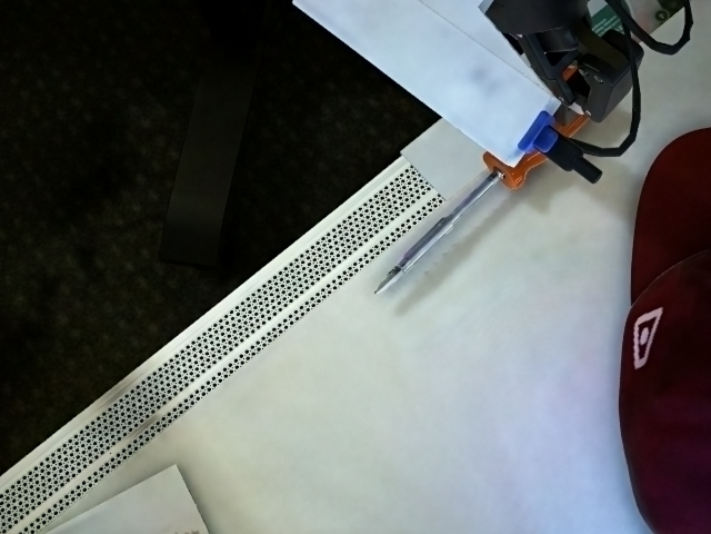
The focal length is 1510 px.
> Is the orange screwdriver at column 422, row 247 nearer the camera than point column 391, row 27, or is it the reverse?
point column 391, row 27
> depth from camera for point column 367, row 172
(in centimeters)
179.8
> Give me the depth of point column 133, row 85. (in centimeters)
187.4
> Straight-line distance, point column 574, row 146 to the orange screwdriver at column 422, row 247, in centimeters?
23.0
